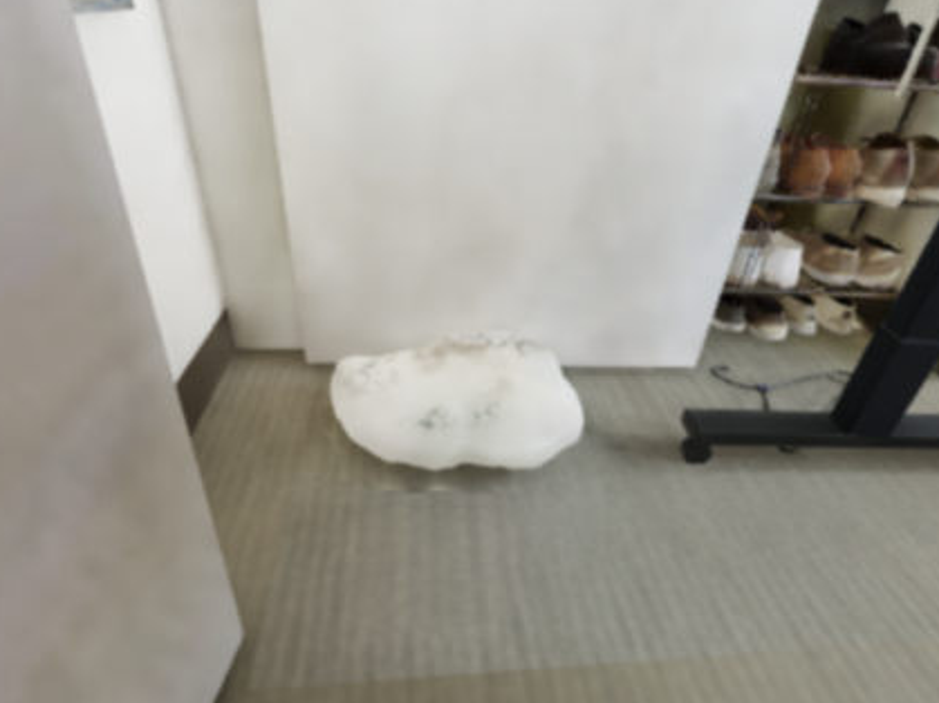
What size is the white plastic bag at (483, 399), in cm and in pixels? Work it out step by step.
Real size: about 40.8 cm
Edges: (333, 403), (578, 398)
Apparent size = sqrt((578 - 333)^2 + (403 - 398)^2) = 245 px
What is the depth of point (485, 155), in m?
0.90
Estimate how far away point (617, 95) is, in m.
0.87
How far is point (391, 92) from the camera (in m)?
0.84
